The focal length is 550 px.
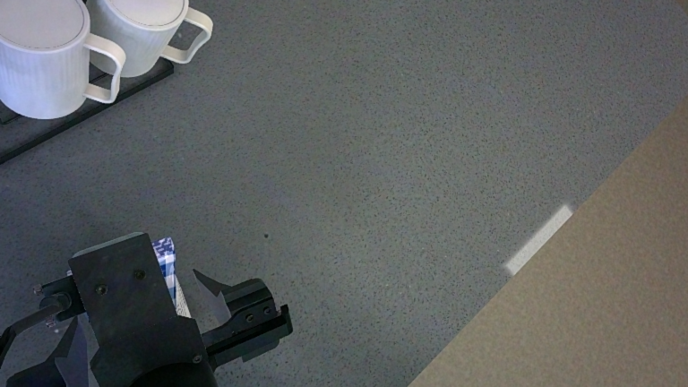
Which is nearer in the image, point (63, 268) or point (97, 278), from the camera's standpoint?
point (97, 278)

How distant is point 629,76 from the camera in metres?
0.842

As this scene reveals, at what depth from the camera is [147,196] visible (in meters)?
0.590

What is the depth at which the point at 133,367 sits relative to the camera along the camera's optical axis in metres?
0.295

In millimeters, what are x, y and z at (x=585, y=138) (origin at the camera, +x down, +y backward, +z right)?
(-80, -788, 349)

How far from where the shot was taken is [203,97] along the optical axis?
0.634m

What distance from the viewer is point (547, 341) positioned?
5.446 feet

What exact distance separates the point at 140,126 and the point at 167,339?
0.366 meters

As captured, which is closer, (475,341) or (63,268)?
(63,268)

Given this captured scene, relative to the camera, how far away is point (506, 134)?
74.9cm

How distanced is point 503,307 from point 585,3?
40.31 inches

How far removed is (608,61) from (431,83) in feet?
1.025

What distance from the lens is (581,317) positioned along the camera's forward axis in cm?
171.5

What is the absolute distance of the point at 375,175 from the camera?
0.676 meters

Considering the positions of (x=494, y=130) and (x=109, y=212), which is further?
(x=494, y=130)

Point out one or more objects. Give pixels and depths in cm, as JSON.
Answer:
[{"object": "black metal cup rack", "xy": [9, 155], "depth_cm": 54.8}]

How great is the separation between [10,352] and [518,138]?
647 mm

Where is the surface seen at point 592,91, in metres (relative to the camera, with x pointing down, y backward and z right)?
(-0.152, -0.813, 0.370)
